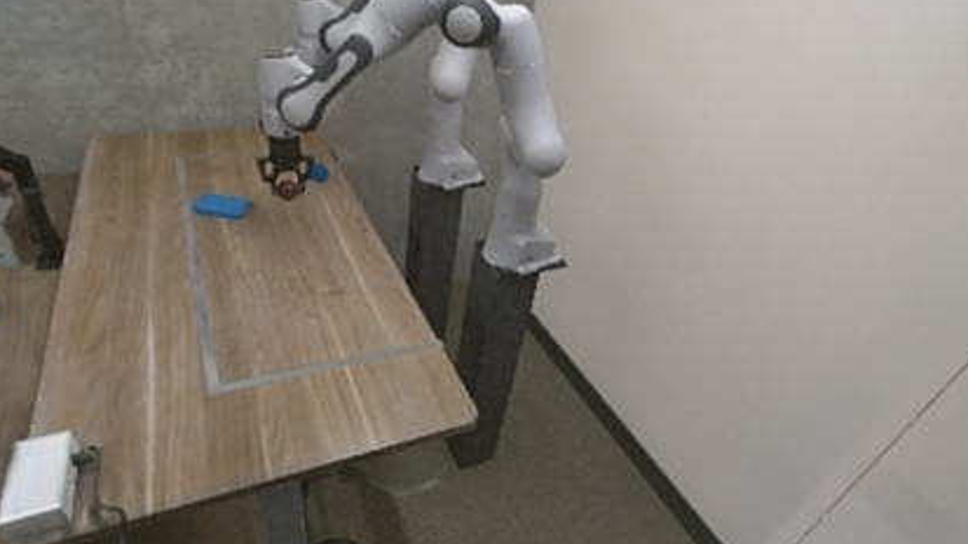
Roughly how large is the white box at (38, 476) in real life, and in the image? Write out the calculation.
Real size ≈ 14.2 cm
Edge pixels: (32, 534), (43, 436)
Size in pixels = √((43 − 32)² + (534 − 436)²) = 99 px
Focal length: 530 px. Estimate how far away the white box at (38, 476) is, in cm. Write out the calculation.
Depth = focal length × real size ÷ size in pixels = 530 × 14.2 ÷ 99 = 76.0 cm
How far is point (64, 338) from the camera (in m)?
1.034
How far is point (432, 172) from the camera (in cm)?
174.6
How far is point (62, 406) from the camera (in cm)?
91.3
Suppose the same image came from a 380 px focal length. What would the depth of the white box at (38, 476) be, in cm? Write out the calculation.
Depth = focal length × real size ÷ size in pixels = 380 × 14.2 ÷ 99 = 54.5 cm
